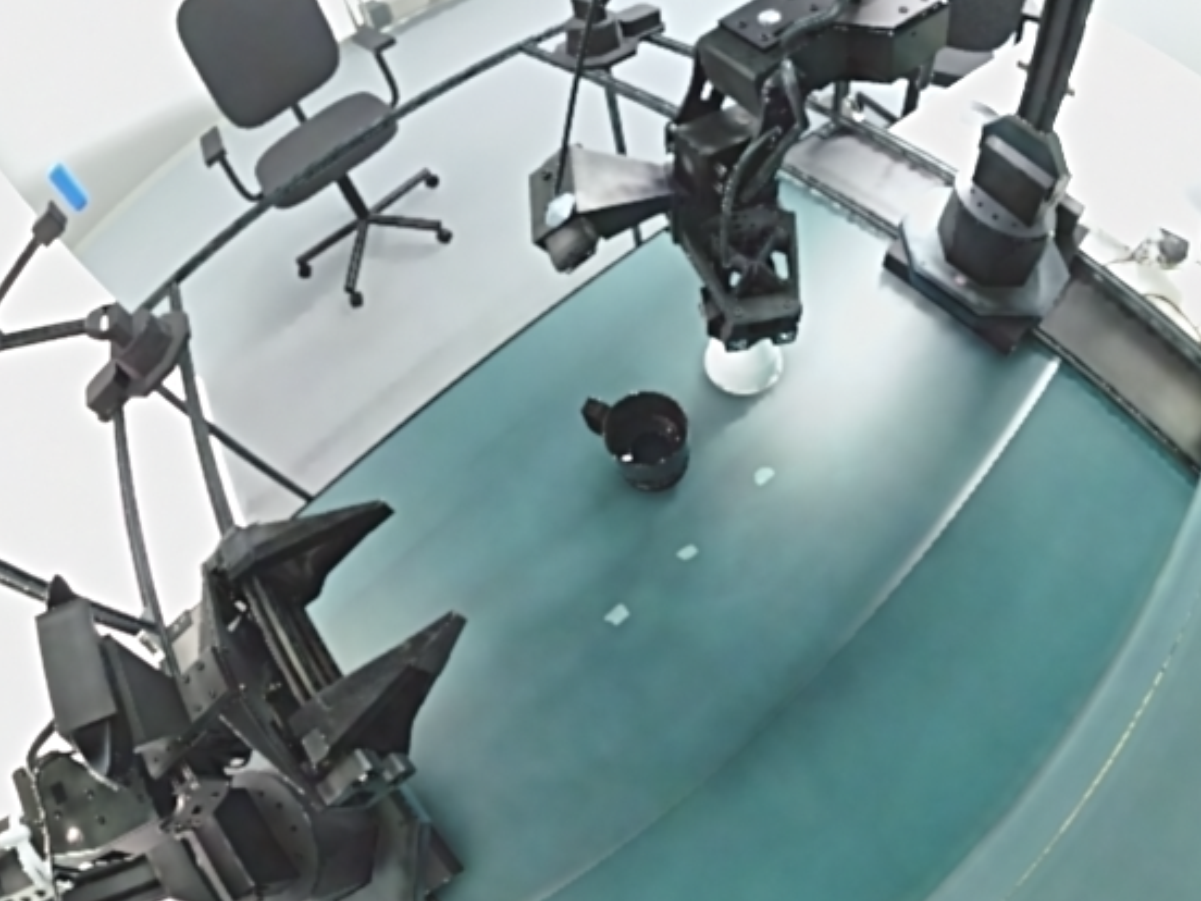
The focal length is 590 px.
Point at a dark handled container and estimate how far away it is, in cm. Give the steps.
Location: (669, 416)
Edges: (631, 394), (643, 491)
Apparent size = sqrt((643 - 631)^2 + (491 - 394)^2) = 98 px
Real size: about 9.2 cm
Distance from the camera = focal length * real size / apparent size = 590 * 9.2 / 98 = 55.4 cm
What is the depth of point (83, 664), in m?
0.126
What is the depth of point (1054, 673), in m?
0.403
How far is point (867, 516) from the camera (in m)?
0.507
